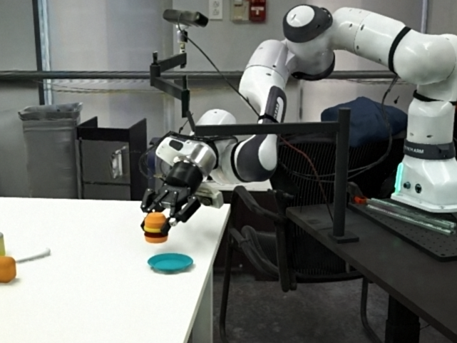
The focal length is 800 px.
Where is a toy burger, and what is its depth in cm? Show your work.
Location: (158, 220)
Endpoints: (156, 212), (156, 243)
Apparent span = 243 - 212 = 31 px
Physical span: about 6.8 cm
Depth = focal length * physical span / apparent span = 800 * 6.8 / 31 = 175.5 cm
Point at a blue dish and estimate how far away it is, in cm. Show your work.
Location: (163, 260)
Endpoints: (146, 262), (193, 262)
Apparent span = 193 - 146 = 47 px
Physical span: about 9.7 cm
Depth = focal length * physical span / apparent span = 800 * 9.7 / 47 = 165.1 cm
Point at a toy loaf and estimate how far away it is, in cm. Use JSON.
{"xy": [6, 272], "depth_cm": 157.3}
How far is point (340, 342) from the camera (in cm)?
317.9
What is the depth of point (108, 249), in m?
1.789
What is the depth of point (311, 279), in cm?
273.9
